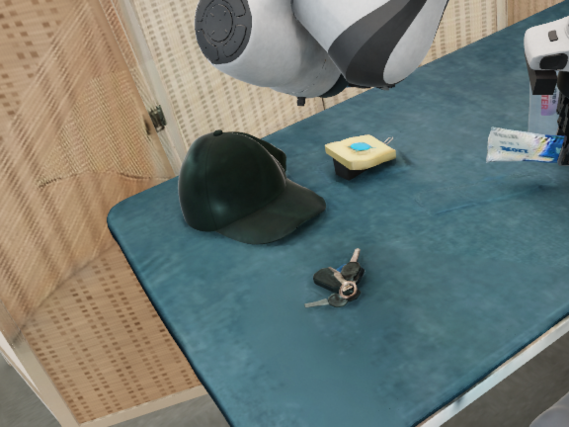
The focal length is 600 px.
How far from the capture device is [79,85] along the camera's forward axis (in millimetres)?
1083

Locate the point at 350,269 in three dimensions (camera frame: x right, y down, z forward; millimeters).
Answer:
(90, 76, 815)

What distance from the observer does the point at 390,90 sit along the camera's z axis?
4.205 feet

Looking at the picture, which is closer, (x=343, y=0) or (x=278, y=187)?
(x=343, y=0)

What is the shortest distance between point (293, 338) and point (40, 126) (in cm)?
66.8

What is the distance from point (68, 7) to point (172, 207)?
369 mm

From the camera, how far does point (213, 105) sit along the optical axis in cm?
122.3

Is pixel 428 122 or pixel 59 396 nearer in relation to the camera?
pixel 428 122

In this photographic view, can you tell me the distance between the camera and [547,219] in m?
0.833

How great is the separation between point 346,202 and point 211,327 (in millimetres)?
312

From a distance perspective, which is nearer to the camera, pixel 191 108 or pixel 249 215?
pixel 249 215

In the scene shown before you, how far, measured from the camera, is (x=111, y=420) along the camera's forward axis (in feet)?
5.135

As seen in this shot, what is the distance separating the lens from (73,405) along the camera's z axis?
1.521 metres

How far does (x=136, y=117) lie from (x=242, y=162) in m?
0.308

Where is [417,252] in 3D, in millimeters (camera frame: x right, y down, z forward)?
(186, 55, 835)

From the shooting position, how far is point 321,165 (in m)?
1.083

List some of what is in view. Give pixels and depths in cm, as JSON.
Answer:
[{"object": "dark cap", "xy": [259, 198], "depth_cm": 94.4}, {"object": "yellow sponge", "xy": [363, 149], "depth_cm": 100.9}]

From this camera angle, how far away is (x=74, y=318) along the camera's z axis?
1.381m
